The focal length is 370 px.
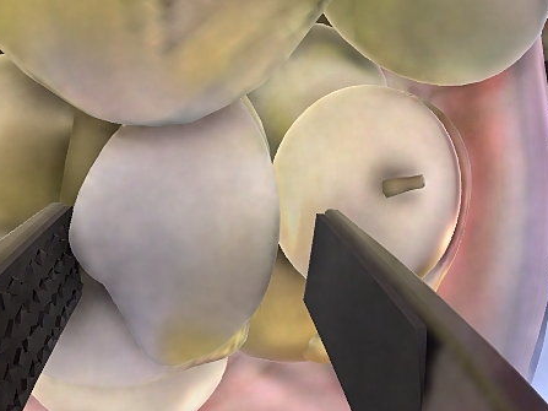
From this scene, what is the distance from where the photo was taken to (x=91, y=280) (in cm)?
8.8

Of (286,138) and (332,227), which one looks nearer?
(332,227)

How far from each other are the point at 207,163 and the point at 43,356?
51 millimetres

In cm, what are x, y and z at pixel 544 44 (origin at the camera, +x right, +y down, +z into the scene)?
(48.6, -28.6, 49.8)

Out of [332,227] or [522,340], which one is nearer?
[332,227]

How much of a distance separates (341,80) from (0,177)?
133 mm

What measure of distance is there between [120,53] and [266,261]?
0.180 ft

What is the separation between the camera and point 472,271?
0.504 ft

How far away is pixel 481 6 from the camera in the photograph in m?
0.081

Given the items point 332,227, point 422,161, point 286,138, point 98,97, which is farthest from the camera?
point 286,138

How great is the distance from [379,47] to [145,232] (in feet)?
0.300

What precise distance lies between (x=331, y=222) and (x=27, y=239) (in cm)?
6.4

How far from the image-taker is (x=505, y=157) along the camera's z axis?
0.130 meters

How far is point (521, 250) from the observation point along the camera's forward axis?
0.405 ft

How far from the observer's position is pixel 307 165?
115 mm

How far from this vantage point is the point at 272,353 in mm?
155

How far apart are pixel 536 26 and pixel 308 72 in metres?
0.093

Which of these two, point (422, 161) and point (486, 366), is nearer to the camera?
point (486, 366)

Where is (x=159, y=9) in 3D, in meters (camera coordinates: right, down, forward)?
(-0.015, -0.028, 0.046)

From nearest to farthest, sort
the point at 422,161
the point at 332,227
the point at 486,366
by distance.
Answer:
the point at 486,366
the point at 332,227
the point at 422,161

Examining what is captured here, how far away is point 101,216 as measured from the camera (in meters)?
0.068

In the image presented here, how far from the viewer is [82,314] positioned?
84 mm

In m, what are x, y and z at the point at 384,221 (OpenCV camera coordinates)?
(0.033, 0.004, 0.108)
